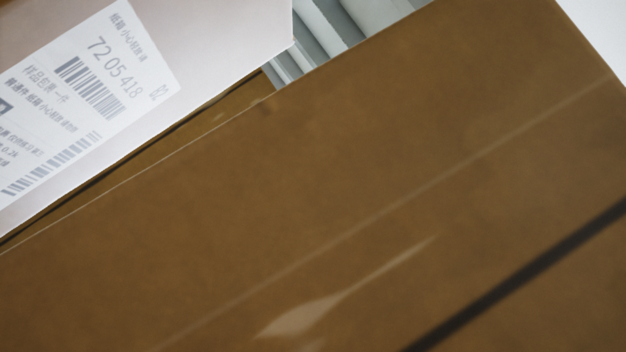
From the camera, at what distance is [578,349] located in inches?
4.23

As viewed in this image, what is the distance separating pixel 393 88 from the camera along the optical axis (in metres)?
0.12

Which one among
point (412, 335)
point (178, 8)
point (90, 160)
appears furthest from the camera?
point (90, 160)

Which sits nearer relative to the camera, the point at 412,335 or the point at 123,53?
the point at 412,335

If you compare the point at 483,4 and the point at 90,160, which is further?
the point at 90,160

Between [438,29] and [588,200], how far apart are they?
0.04 meters

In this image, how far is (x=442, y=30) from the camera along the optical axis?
123 millimetres

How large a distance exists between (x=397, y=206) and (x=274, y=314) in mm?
28

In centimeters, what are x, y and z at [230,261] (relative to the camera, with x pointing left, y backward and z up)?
(1.4, -11.2, -1.4)

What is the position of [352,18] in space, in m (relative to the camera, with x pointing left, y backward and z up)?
(-0.042, -0.707, 0.168)

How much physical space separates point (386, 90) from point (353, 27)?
60.4 cm

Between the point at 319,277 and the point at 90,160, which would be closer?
the point at 319,277

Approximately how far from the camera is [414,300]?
109 mm

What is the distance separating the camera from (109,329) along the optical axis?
0.357 ft

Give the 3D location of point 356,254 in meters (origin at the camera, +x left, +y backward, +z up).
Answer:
(-0.007, -0.112, -0.013)

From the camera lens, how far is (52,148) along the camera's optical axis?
0.23 meters

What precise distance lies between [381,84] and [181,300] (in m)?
0.05

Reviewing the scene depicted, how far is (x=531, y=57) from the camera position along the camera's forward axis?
12.1 centimetres

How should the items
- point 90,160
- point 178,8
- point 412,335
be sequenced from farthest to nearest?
1. point 90,160
2. point 178,8
3. point 412,335

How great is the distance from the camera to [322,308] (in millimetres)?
109

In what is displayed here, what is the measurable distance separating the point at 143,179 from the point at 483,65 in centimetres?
6.4

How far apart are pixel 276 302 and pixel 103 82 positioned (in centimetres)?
12.8

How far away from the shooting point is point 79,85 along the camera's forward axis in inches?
7.99
